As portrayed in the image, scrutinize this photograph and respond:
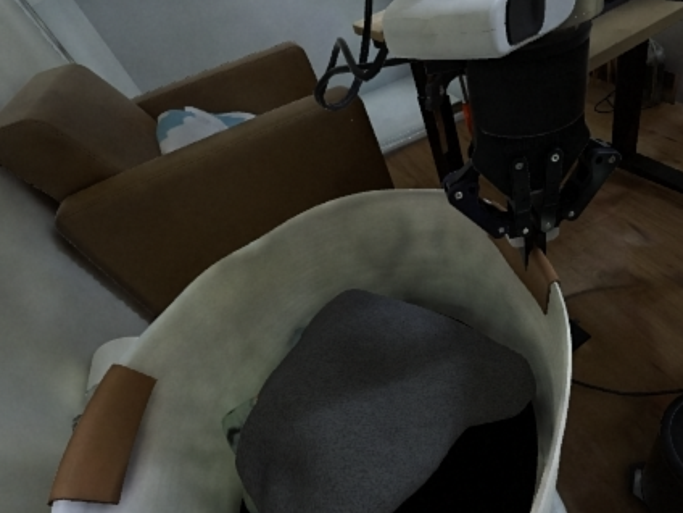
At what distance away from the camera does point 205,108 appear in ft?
5.370

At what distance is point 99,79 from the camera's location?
4.878ft

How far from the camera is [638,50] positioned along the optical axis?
113.7 cm

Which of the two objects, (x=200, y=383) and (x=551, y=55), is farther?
(x=200, y=383)

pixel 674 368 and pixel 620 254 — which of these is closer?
pixel 674 368

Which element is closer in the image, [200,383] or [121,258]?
[200,383]

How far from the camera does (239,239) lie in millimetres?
1178

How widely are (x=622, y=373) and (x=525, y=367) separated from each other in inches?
32.51

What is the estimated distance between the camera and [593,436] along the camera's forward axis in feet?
2.801

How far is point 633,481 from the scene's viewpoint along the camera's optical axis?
0.746 meters

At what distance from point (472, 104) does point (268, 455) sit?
0.316 metres

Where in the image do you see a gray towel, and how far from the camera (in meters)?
(397,405), 0.359 meters

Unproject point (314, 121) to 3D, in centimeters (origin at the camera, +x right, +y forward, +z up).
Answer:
(-3.8, 105.9, 31.9)

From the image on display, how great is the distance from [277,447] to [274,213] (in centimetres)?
85.4

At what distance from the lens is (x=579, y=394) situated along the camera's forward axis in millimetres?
937

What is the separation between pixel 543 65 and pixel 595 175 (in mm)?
101

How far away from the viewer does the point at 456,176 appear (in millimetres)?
285

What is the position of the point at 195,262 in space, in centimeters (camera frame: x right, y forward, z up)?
(-33.4, 118.3, -2.0)
